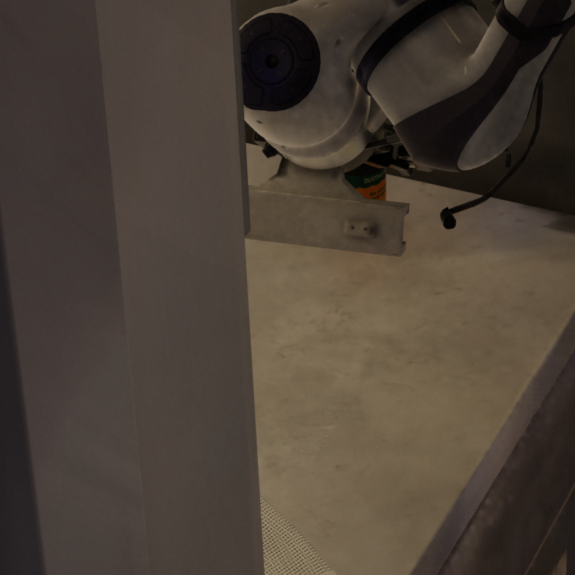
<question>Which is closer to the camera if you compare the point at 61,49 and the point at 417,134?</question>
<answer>The point at 61,49</answer>
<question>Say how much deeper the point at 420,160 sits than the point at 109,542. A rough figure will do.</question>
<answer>0.7 m</answer>
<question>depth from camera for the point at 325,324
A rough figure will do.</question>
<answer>2.1 m</answer>
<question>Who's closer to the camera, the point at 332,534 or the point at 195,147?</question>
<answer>The point at 195,147</answer>
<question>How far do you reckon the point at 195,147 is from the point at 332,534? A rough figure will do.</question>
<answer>0.8 m</answer>
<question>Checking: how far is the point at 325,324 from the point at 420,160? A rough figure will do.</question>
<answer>0.3 m</answer>
